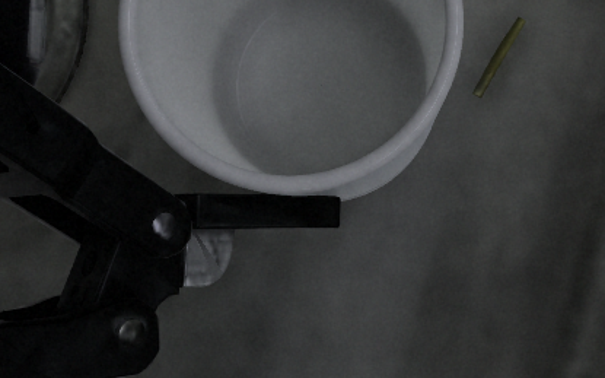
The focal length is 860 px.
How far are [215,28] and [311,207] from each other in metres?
0.075

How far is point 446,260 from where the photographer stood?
0.275m

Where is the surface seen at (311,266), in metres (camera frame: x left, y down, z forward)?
(-0.003, 0.025, 0.282)

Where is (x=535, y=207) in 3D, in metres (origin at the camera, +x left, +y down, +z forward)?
(-0.074, 0.006, 0.270)

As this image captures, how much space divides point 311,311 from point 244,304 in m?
0.022

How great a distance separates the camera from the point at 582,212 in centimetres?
26.7

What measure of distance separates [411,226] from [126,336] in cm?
14.1

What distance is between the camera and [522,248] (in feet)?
0.885

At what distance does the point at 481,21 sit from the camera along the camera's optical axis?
0.276m

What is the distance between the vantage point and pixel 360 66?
0.814 feet

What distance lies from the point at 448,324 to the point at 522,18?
0.102m

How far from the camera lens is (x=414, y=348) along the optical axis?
0.275m

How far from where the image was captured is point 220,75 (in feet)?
0.813

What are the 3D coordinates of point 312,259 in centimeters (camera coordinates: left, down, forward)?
(-0.4, 2.3, 28.2)

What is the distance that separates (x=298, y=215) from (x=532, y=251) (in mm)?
117

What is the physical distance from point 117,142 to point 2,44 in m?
0.150

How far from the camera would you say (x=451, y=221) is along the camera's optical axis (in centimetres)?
27.5

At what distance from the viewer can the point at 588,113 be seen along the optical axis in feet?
0.879
